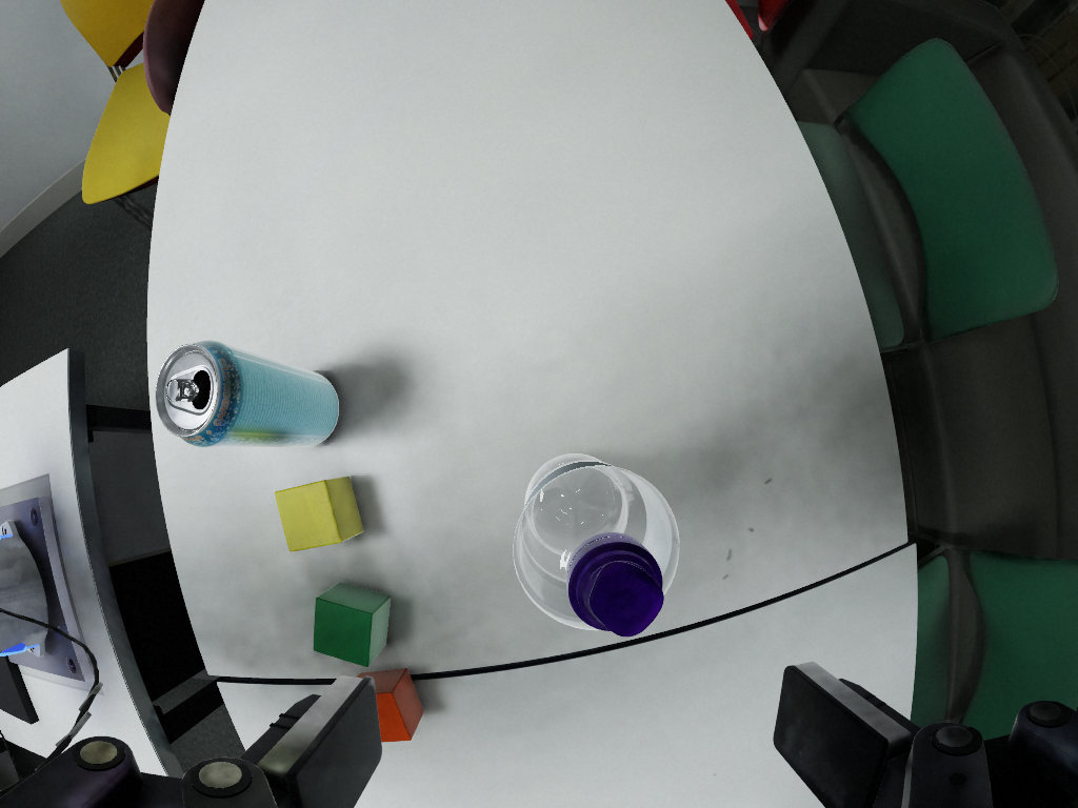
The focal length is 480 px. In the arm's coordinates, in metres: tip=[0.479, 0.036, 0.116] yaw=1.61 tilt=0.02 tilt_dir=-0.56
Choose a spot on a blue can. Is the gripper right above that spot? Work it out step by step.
Blue can: pixel (279, 402)
Where the gripper would land: (566, 598)
Gap right in the picture ≈ -0.182 m
Gap up in the picture ≈ 0.082 m
Picture right, in the arm's axes = (cos(yaw), sin(yaw)) = (cos(1.61), sin(1.61)) = (-0.039, 0.999)
Picture up, in the arm's axes = (-sin(yaw), cos(yaw)) = (-0.999, -0.039)
Move = gap right × picture right + gap up × picture up = -0.182 × (-0.039, 0.999) + 0.082 × (-0.999, -0.039) = (-0.075, -0.185) m
Goal = tip + move = (0.479, 0.036) + (-0.075, -0.185) = (0.404, -0.149) m
Length of the move = √((-0.075)² + (-0.185)²) = 0.200 m
Lined up (within 0.02 m)? 0.200 ≥ 0.02, so no
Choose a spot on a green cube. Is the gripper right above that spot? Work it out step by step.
Green cube: pixel (359, 627)
Where the gripper would land: (566, 598)
Gap right in the picture ≈ -0.151 m
Gap up in the picture ≈ -0.088 m
Picture right, in the arm's axes = (cos(yaw), sin(yaw)) = (cos(1.61), sin(1.61)) = (-0.039, 0.999)
Picture up, in the arm's axes = (-sin(yaw), cos(yaw)) = (-0.999, -0.039)
Move = gap right × picture right + gap up × picture up = -0.151 × (-0.039, 0.999) + (-0.088) × (-0.999, -0.039) = (0.094, -0.147) m
Goal = tip + move = (0.479, 0.036) + (0.094, -0.147) = (0.573, -0.111) m
Length of the move = √(0.094² + (-0.147)²) = 0.174 m
Lined up (within 0.02 m)? 0.174 ≥ 0.02, so no
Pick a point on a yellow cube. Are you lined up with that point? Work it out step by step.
Yellow cube: pixel (308, 514)
Where the gripper would land: (566, 598)
Gap right in the picture ≈ -0.189 m
Gap up in the picture ≈ -0.001 m
Picture right, in the arm's axes = (cos(yaw), sin(yaw)) = (cos(1.61), sin(1.61)) = (-0.039, 0.999)
Picture up, in the arm's axes = (-sin(yaw), cos(yaw)) = (-0.999, -0.039)
Move = gap right × picture right + gap up × picture up = -0.189 × (-0.039, 0.999) + (-0.001) × (-0.999, -0.039) = (0.008, -0.189) m
Goal = tip + move = (0.479, 0.036) + (0.008, -0.189) = (0.487, -0.153) m
Length of the move = √(0.008² + (-0.189)²) = 0.189 m
Lined up (within 0.02 m)? 0.189 ≥ 0.02, so no
